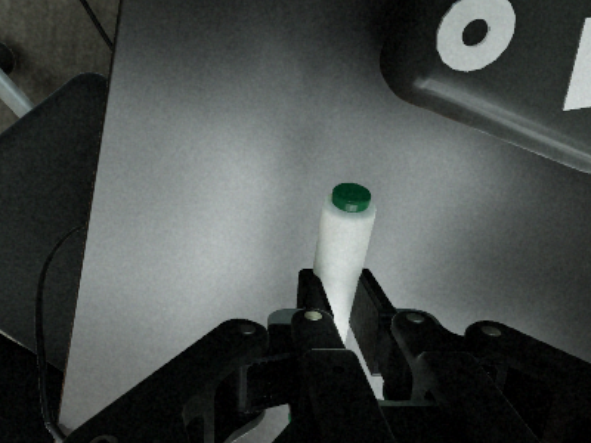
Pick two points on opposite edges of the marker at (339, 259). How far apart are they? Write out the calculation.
Real size ≈ 1.7 cm
Endpoints: (314, 254), (363, 265)
Apparent size = sqrt((363 - 314)^2 + (265 - 254)^2) = 50 px
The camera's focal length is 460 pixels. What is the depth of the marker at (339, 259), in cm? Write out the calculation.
Distance = focal length * real size / apparent size = 460 * 1.7 / 50 = 15.6 cm
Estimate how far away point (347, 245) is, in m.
0.15
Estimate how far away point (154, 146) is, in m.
0.19
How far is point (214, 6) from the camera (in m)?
0.16
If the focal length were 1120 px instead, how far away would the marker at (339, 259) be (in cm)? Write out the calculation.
Distance = focal length * real size / apparent size = 1120 * 1.7 / 50 = 38.1 cm
